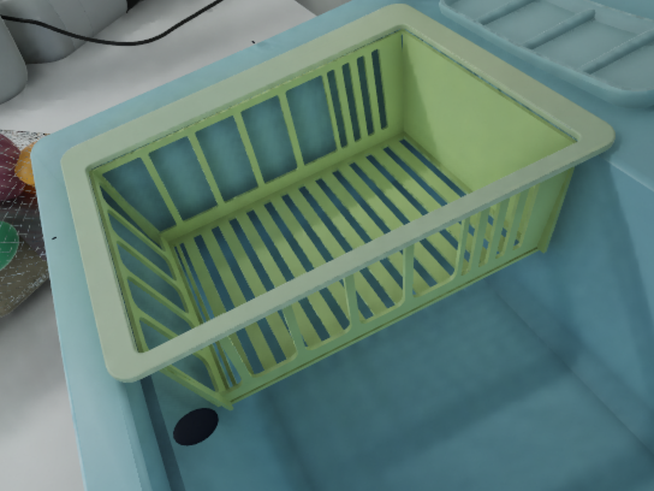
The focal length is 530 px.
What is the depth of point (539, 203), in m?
0.20
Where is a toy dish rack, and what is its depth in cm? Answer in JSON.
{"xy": [494, 165], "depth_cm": 22.4}
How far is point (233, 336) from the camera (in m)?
0.23
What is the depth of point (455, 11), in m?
0.24
